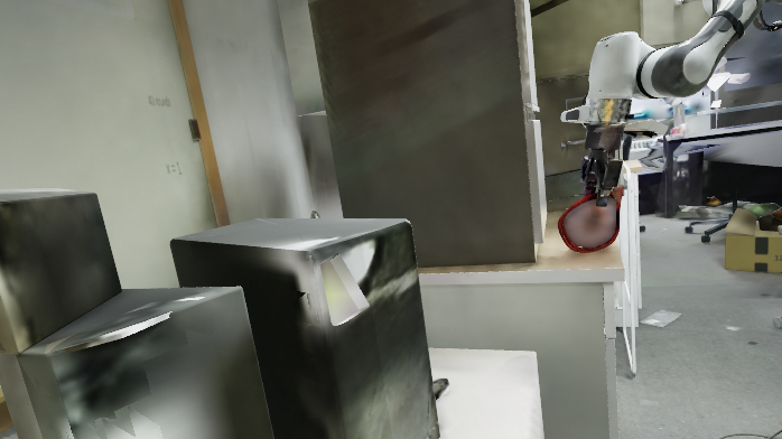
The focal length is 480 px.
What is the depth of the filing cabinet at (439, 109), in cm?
109.0
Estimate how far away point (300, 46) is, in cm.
165.4
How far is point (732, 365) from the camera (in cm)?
216.1
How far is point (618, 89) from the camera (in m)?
0.984
